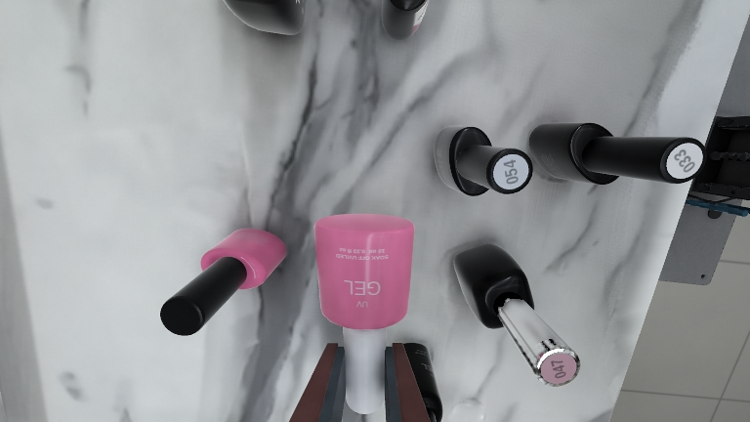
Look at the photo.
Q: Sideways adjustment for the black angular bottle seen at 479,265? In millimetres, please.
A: right by 58 millimetres
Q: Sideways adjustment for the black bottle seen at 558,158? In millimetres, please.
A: right by 92 millimetres
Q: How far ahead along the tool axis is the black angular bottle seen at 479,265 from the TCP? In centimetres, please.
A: roughly 4.3 centimetres
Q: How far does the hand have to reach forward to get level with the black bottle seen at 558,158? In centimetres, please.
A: roughly 3.2 centimetres
